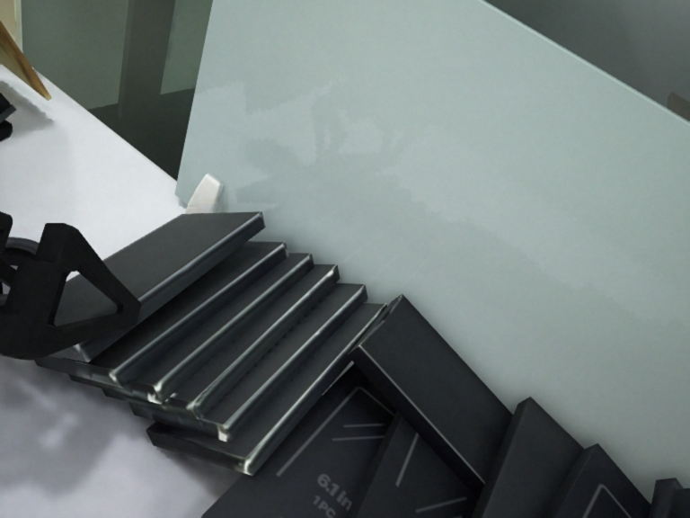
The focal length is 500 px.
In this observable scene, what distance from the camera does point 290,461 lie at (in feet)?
1.022

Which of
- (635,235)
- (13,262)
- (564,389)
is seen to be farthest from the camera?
(13,262)

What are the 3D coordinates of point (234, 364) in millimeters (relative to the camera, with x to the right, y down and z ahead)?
(-73, 70, 330)

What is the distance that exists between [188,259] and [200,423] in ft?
0.375

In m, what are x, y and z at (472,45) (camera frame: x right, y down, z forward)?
(0.079, -0.133, 0.309)

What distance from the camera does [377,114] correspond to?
0.361 m

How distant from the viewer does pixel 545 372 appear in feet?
1.246

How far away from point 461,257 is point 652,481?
0.219 meters

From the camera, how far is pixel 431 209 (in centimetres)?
37.1

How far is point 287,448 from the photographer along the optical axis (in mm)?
318

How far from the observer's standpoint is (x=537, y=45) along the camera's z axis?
0.291 metres

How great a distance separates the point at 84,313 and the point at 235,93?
0.709 ft

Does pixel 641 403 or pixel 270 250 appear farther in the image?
pixel 270 250

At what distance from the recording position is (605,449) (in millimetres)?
381

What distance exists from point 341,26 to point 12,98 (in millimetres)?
403

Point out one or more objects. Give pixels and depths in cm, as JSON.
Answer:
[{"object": "heaped black box", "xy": [471, 445], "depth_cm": 35.1}]

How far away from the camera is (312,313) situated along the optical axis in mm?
405

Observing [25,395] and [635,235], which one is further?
[25,395]
